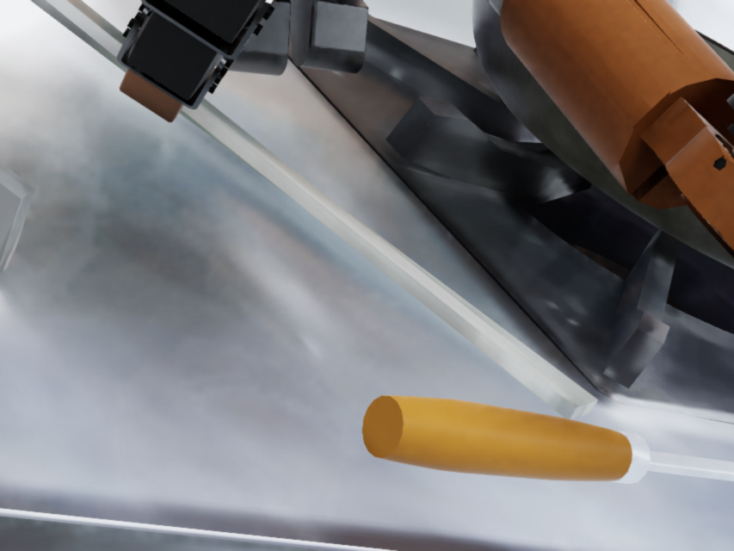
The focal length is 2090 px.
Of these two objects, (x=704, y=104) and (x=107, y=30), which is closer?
(x=704, y=104)

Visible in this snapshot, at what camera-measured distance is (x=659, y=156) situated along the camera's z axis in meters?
0.644

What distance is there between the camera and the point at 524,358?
31.17 inches

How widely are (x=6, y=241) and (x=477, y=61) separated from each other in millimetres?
572

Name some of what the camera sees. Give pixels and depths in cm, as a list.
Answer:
- utensil [463,432]: 66.9 cm

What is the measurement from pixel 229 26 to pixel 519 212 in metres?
0.256

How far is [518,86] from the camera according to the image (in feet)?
3.122

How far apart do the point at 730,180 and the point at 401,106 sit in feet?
1.397

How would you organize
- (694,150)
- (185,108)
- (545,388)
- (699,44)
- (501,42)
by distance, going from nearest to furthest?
(694,150) → (699,44) → (545,388) → (185,108) → (501,42)

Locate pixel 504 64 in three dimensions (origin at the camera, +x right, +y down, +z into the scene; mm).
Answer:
(63, -97, 958)

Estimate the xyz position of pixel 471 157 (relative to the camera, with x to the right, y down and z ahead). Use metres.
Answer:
(0.048, -0.054, 0.956)

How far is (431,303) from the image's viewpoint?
80.0cm

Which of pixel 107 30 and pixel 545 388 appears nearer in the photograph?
pixel 545 388

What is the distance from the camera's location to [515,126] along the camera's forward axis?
1.050 m

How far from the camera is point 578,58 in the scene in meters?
0.673

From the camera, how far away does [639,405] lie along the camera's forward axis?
82.7 centimetres

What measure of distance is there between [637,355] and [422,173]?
0.568 ft

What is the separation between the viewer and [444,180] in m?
0.953
